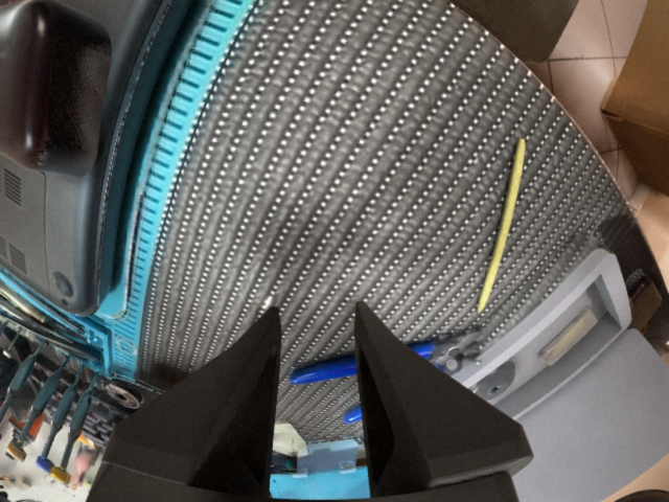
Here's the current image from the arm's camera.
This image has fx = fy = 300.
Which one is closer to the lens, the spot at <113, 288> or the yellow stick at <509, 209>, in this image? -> It looks like the yellow stick at <509, 209> is nearer.
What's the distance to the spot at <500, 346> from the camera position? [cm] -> Looks like 15.9 centimeters.
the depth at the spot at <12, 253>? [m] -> The spot at <12, 253> sits about 0.107 meters away.
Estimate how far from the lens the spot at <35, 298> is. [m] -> The spot at <35, 298> sits about 0.148 meters away.
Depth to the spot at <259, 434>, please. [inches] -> About 3.3 inches from the camera.
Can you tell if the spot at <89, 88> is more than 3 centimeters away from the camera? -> Yes
